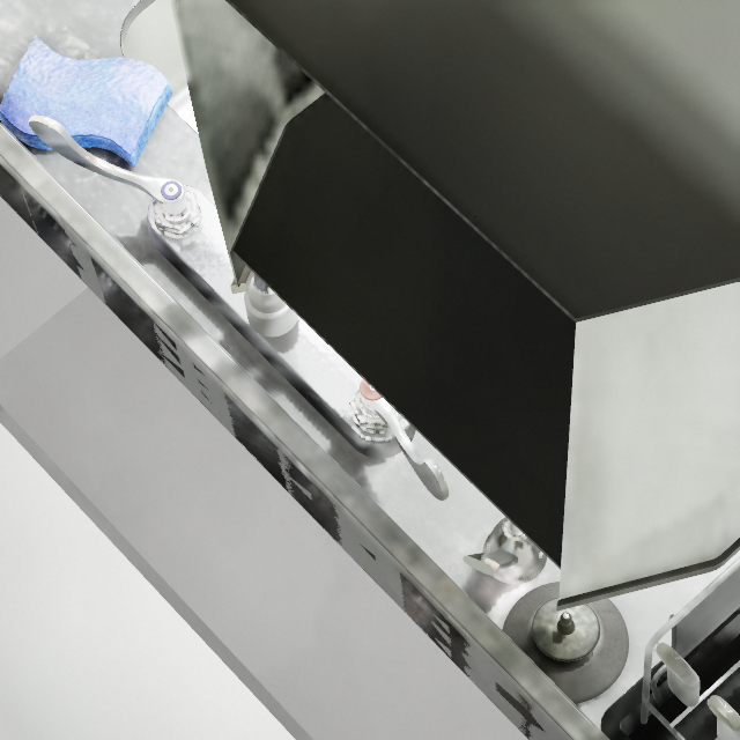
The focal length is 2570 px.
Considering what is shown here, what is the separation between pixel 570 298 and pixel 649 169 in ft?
0.217

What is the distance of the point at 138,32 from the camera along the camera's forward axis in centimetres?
192.1

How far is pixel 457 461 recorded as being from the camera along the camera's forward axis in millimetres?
1336

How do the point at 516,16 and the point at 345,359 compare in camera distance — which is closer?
the point at 516,16

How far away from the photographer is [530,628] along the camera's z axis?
1.665 metres

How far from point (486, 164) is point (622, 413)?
0.473ft

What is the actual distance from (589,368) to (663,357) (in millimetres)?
34

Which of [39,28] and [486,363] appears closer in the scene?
[486,363]

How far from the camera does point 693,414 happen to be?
1150mm

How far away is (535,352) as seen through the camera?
1.359 m

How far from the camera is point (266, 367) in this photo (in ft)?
5.808

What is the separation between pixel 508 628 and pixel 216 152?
491 mm

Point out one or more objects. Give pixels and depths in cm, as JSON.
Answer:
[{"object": "faucet handle", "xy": [375, 404], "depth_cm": 168.6}]

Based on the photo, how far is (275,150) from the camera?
1420 mm

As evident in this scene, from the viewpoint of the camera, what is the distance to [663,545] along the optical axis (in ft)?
4.294

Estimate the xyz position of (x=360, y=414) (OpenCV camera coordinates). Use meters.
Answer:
(-0.007, 0.030, 1.711)

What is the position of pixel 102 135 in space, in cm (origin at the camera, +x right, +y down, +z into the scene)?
(-19.0, -16.6, 182.6)

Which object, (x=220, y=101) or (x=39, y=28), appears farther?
(x=39, y=28)
